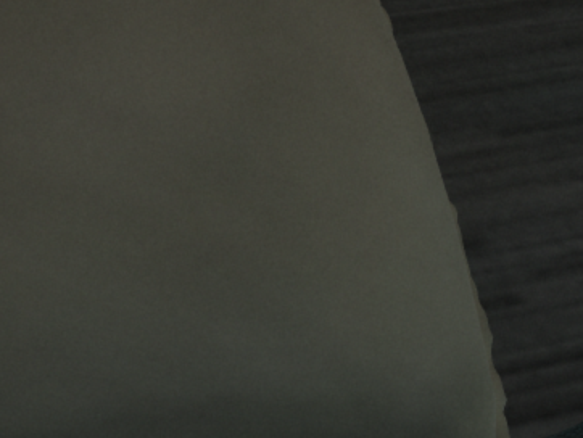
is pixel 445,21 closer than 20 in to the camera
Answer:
no
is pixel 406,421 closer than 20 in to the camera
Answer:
yes
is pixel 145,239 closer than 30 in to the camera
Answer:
yes
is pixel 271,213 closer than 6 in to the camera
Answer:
no
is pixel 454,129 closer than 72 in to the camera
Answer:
yes
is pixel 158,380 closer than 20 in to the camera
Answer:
yes
